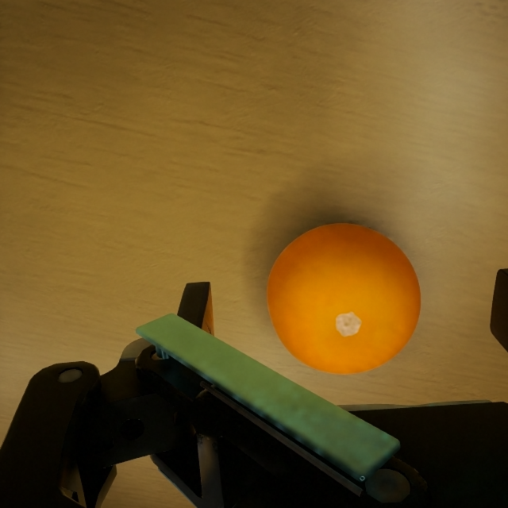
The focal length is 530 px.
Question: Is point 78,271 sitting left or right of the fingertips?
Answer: Looks like left.

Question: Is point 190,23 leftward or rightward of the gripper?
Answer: For point 190,23, it's left.

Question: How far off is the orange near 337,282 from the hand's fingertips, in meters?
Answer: Looks like 0.063 m.

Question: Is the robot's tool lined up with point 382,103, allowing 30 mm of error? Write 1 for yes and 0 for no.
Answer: 0

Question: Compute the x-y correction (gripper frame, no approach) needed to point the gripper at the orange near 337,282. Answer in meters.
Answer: It's 0.009 m right and 0.024 m down.

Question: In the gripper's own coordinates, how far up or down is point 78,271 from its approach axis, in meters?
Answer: Go 0.043 m down.

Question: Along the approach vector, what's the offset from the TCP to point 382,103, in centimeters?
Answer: Approx. 11.1 cm.

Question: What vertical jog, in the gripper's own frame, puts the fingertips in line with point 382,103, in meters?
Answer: It's 0.047 m up.

